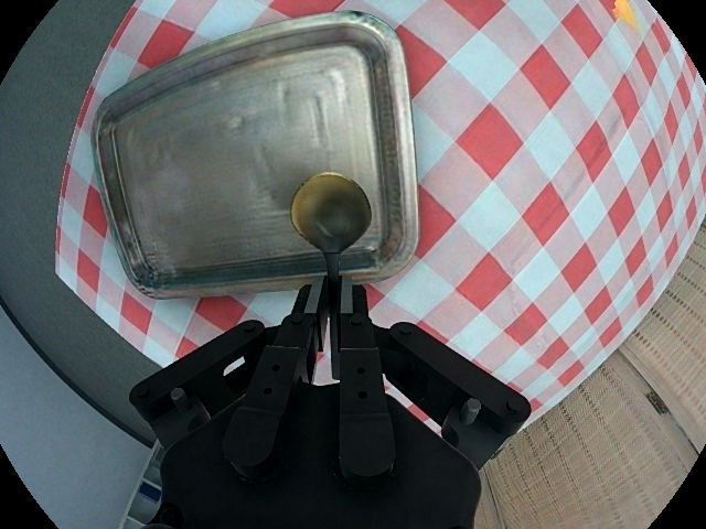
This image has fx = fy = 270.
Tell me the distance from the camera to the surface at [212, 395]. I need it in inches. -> 3.1 inches.
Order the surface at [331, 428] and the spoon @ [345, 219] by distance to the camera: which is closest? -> The surface at [331, 428].
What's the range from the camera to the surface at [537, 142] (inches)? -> 6.2 inches.
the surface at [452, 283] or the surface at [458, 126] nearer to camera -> The surface at [458, 126].
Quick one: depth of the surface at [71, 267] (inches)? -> 7.9 inches.
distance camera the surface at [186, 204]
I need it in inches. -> 6.9 inches.
